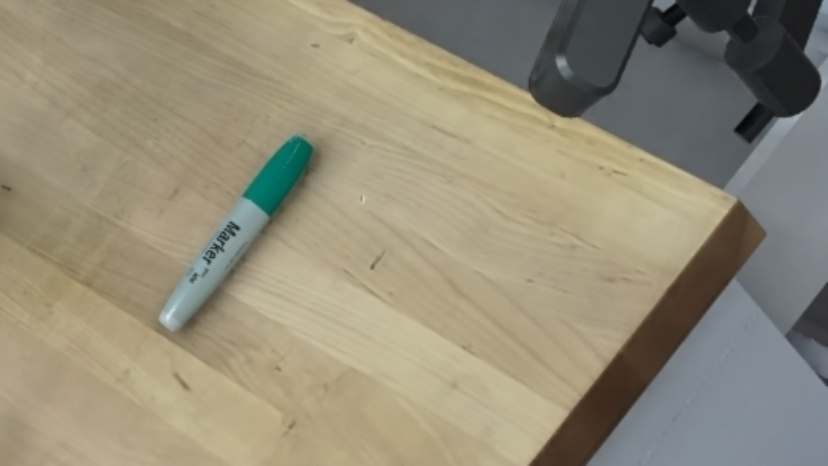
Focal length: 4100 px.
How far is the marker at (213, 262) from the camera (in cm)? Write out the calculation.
True size ~ 8.9 cm
Endpoints: (166, 326), (256, 206)
Size in pixels = sqrt((256 - 166)**2 + (326 - 206)**2) = 150 px
Depth = focal length * true size / size in pixels = 4100 * 8.9 / 150 = 243.3 cm
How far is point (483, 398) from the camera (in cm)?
224.6
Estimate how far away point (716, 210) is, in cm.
223.3
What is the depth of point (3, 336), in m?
2.490
